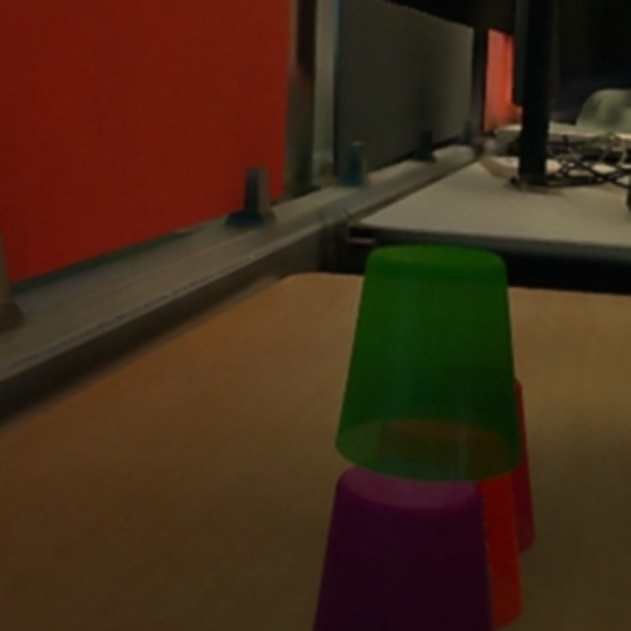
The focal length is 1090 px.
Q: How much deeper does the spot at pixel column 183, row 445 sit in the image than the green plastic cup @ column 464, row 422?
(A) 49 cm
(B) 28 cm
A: B
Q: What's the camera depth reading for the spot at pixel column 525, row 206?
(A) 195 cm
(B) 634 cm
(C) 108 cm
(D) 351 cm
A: A
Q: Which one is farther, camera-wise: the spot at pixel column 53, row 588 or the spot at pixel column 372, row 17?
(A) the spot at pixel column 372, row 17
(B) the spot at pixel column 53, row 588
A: A
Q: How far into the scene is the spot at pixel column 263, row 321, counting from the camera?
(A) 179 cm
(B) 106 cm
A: B
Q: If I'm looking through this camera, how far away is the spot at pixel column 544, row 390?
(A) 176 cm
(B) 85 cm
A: B
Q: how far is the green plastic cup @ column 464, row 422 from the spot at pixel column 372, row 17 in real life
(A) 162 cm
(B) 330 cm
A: A
